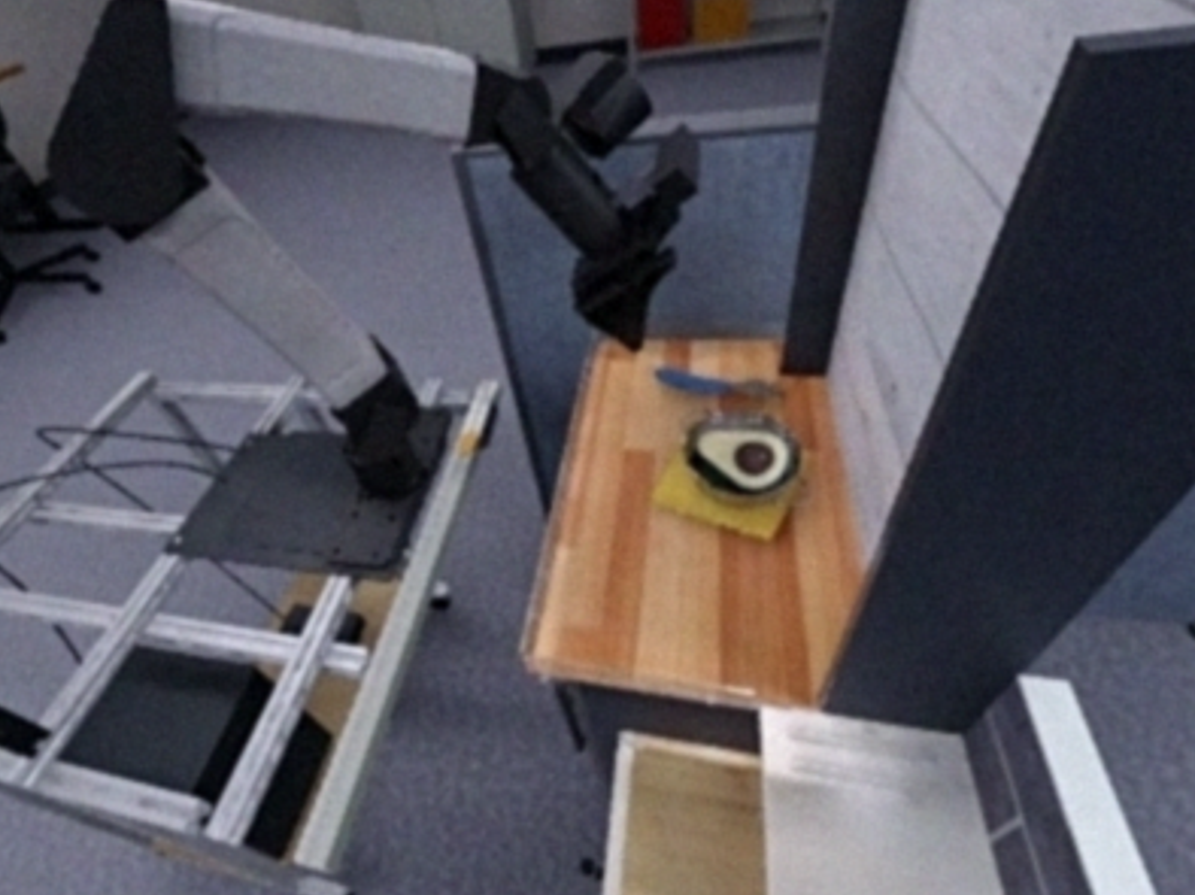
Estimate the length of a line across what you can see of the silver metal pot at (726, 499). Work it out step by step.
Actual span ~ 10.0 cm
Opposite edges: (685, 459), (799, 459)
Apparent span = 799 - 685 = 114 px
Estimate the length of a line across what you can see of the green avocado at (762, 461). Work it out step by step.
Actual span ~ 7.0 cm
Opposite edges: (709, 461), (791, 461)
Apparent span = 791 - 709 = 82 px
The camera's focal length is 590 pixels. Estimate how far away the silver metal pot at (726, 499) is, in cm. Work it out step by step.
Depth = focal length * actual span / apparent span = 590 * 10.0 / 114 = 51.8 cm
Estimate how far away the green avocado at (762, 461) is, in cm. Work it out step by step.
Depth = focal length * actual span / apparent span = 590 * 7.0 / 82 = 50.4 cm
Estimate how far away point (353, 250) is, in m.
2.362
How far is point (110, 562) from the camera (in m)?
1.382
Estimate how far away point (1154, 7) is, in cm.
18.6
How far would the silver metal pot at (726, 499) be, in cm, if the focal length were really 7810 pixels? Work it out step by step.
Depth = focal length * actual span / apparent span = 7810 * 10.0 / 114 = 685.1 cm
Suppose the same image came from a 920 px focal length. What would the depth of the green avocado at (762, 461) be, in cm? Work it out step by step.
Depth = focal length * actual span / apparent span = 920 * 7.0 / 82 = 78.5 cm
